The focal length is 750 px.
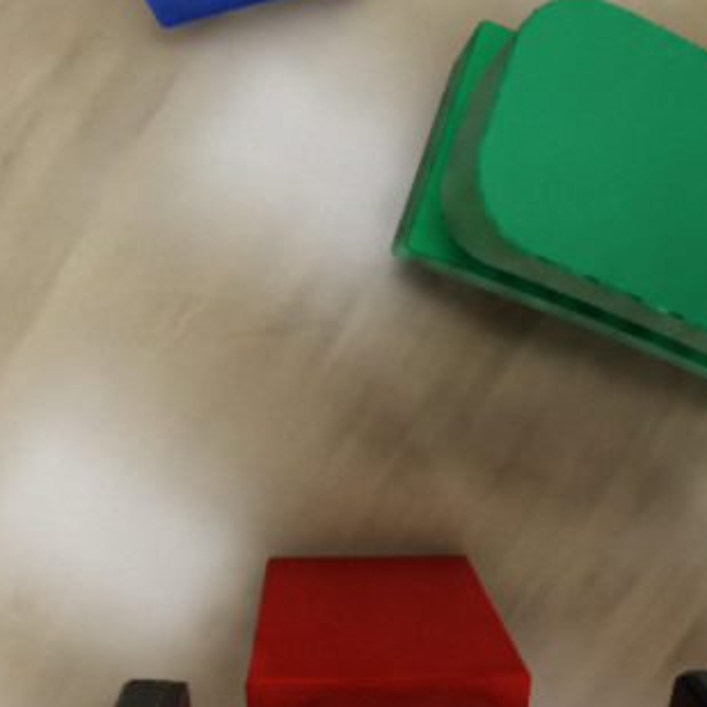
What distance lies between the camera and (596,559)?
4.46 inches

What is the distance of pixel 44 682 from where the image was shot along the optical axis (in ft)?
0.364

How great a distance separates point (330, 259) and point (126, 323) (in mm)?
31

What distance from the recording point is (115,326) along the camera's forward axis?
0.107m

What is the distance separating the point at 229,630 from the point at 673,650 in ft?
0.251

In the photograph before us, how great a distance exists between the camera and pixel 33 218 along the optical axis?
10.5cm

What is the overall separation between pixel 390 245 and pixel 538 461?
0.039m

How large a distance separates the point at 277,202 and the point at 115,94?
0.097 ft

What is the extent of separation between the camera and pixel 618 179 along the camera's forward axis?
68mm

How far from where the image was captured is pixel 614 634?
0.115 meters

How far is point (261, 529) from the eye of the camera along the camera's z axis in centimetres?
11.0

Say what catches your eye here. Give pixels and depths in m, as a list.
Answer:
- green block (625, 131): 0.068 m

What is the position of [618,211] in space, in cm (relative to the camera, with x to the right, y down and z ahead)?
(2.5, -1.4, 6.9)

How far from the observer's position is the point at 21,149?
4.08 inches

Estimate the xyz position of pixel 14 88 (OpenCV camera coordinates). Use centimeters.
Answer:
(-5.1, -4.2, 10.3)
